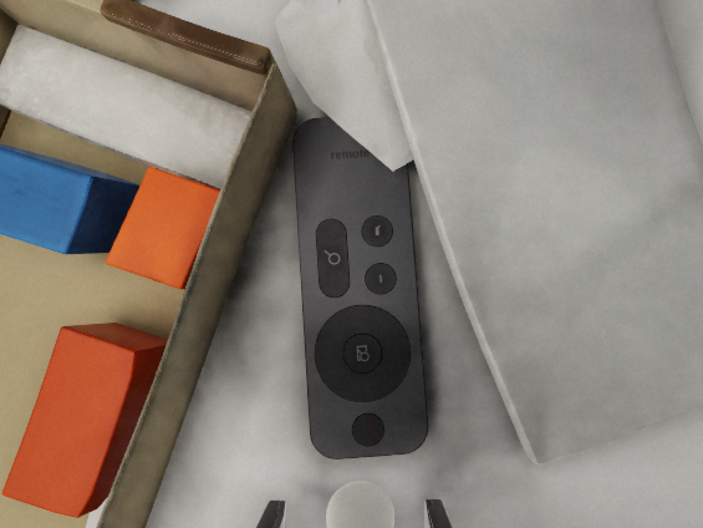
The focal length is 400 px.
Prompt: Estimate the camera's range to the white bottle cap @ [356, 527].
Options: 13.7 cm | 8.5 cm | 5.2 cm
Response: 13.7 cm

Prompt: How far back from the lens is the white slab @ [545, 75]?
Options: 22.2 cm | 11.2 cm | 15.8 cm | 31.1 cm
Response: 15.8 cm

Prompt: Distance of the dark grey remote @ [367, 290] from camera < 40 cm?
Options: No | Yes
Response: Yes

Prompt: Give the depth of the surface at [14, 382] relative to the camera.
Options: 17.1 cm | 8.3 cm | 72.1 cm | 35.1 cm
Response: 17.1 cm

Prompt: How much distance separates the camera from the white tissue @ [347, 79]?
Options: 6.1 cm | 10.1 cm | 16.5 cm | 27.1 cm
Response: 16.5 cm

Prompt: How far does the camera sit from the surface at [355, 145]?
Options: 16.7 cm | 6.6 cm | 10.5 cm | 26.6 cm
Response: 16.7 cm

